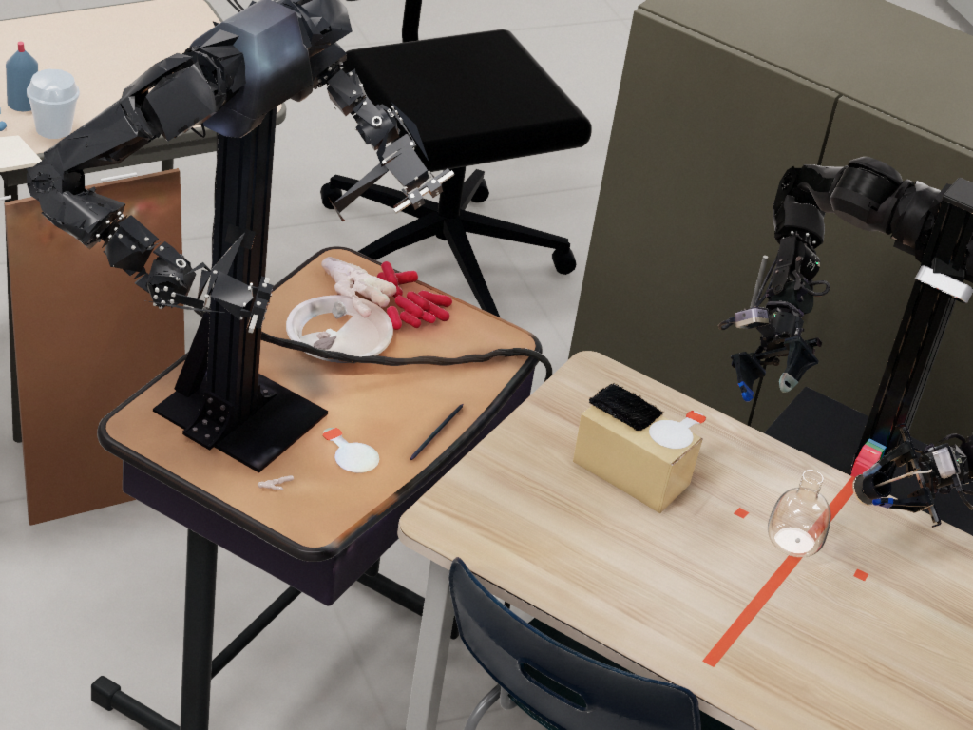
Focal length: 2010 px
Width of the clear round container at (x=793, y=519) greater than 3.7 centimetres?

yes

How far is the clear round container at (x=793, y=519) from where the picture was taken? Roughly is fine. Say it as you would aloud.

three hundred fifteen centimetres

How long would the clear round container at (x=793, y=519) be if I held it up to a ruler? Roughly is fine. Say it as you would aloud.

fourteen centimetres

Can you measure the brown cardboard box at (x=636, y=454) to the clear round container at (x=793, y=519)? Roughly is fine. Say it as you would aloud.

twenty-seven centimetres

